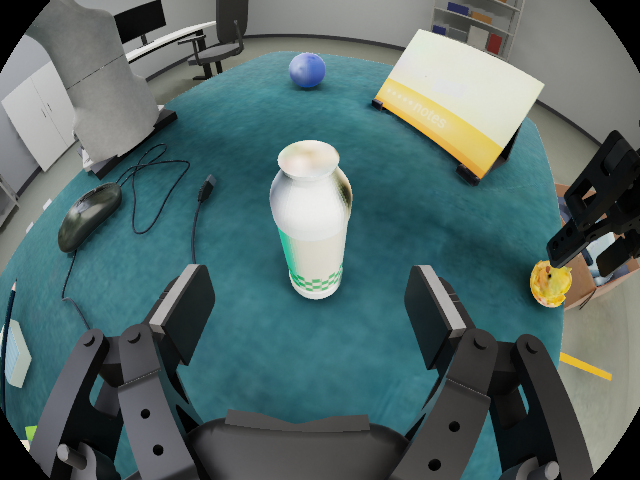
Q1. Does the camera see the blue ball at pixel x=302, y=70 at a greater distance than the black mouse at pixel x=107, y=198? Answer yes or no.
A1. yes

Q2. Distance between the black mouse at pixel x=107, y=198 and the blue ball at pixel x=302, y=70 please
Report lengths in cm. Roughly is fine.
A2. 34

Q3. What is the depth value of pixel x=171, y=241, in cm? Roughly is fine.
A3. 21

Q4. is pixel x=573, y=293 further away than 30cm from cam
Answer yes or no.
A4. yes

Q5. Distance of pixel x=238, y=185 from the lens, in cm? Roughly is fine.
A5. 25

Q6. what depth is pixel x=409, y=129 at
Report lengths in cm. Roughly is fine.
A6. 31

